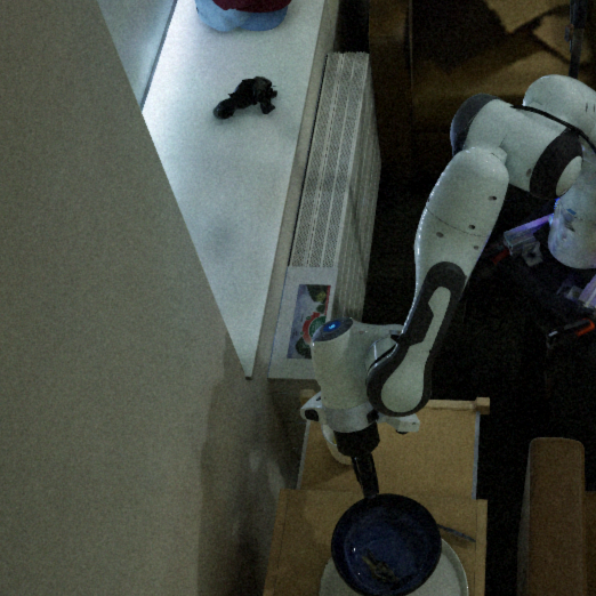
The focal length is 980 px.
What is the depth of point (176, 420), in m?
1.558
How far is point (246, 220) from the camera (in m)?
2.200
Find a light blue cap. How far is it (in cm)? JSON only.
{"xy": [258, 19], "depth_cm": 255.1}
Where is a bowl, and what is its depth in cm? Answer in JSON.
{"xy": [415, 544], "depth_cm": 172.0}
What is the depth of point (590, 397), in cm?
274.4
